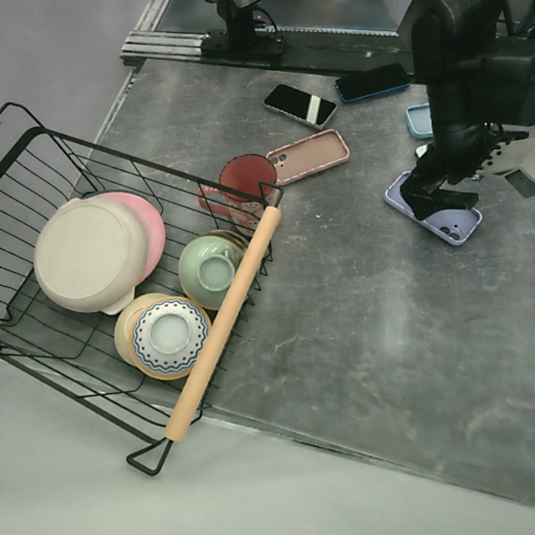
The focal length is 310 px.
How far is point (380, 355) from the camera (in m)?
0.467
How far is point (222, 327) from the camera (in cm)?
30.2
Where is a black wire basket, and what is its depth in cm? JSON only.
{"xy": [247, 276], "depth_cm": 32.0}
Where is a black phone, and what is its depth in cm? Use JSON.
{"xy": [292, 105], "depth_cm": 65.1}
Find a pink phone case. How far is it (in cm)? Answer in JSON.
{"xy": [317, 149], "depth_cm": 61.1}
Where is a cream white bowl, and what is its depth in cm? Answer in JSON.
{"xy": [99, 251], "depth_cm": 49.2}
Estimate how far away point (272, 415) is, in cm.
45.1
